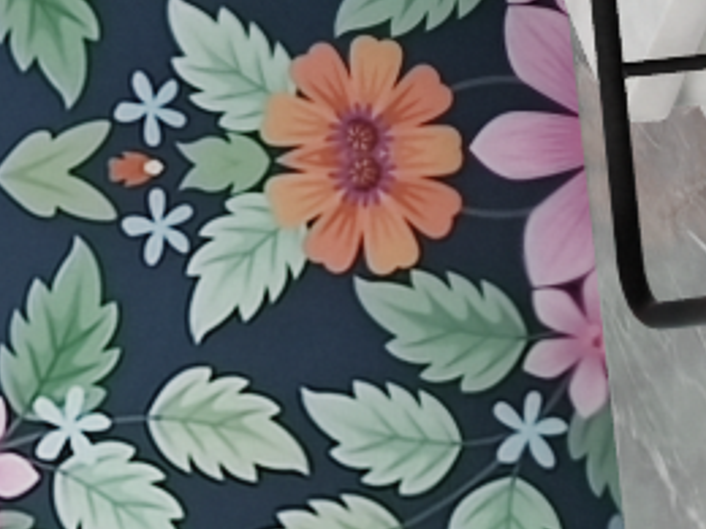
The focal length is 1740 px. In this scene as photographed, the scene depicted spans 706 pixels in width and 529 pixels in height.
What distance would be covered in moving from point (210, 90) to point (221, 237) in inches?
2.56

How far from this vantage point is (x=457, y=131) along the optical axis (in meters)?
0.781

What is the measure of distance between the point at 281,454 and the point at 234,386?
3.5cm

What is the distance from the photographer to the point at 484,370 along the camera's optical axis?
0.777 meters

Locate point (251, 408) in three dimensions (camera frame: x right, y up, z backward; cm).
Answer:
(-4.4, -6.2, -75.7)

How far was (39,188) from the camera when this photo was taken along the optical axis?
0.742m

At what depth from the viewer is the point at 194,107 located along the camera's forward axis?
759 mm

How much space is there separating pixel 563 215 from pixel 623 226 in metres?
0.437

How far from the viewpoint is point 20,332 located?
2.419 feet

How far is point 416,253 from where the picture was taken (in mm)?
774

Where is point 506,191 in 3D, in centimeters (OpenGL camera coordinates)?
(6.8, 3.3, -78.4)

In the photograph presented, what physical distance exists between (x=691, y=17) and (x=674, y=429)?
197mm

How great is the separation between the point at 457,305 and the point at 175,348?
0.415ft

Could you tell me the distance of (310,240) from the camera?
76.6 cm

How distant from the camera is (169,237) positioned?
29.66 inches

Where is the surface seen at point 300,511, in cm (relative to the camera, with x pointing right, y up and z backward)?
(-2.3, -10.7, -75.8)

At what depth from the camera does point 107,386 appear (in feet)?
2.442
